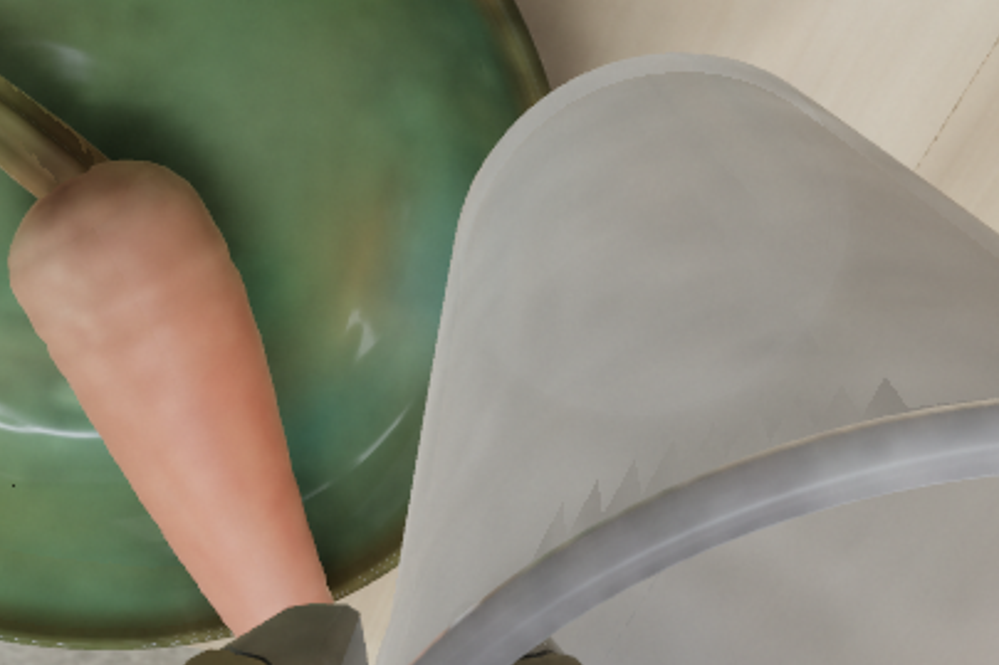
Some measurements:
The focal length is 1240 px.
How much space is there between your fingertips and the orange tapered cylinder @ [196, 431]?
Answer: 12.4 cm
